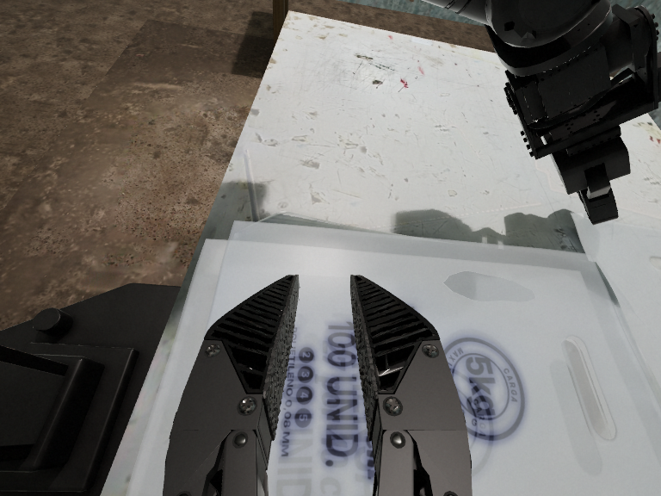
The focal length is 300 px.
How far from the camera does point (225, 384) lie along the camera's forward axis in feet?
0.298

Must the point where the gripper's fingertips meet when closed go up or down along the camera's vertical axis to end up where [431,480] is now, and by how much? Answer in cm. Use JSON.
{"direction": "down", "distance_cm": 3.9}

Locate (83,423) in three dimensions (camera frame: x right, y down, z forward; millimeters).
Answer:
(-479, 339, 578)

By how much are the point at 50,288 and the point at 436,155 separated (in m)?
1.264

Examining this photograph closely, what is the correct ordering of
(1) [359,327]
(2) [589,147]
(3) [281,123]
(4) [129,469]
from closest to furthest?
(1) [359,327], (4) [129,469], (2) [589,147], (3) [281,123]

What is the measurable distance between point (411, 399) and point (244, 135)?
427 millimetres

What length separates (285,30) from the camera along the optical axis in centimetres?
60.4

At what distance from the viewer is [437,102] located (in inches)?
21.42

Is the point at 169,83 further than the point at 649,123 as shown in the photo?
Yes

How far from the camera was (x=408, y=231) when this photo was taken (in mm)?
382

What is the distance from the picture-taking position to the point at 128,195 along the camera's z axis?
1235 mm

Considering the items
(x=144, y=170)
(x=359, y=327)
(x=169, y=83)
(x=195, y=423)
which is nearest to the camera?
(x=195, y=423)

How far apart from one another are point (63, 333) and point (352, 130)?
0.768 metres

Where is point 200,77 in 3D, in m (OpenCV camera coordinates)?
(-0.745, -0.976, 1.707)

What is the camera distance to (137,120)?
1462 mm

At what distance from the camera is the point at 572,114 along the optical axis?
0.975 feet

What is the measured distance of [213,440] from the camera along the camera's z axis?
0.078 metres

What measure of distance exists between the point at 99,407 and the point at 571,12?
2.864 ft

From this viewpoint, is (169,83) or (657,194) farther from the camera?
(169,83)

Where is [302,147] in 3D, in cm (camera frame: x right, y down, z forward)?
(-4.1, -14.6, 43.5)

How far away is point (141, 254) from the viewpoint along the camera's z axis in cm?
111.1

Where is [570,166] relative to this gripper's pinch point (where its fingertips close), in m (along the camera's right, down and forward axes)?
(0.257, -0.102, 0.164)

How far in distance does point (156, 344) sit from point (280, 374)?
72.4 centimetres

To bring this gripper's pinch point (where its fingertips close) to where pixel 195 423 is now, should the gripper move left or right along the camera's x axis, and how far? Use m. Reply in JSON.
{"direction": "left", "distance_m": 0.034}

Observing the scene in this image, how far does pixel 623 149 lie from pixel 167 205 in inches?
53.13

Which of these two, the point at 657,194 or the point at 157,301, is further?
the point at 157,301

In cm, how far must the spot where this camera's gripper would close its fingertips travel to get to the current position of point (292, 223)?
20.4
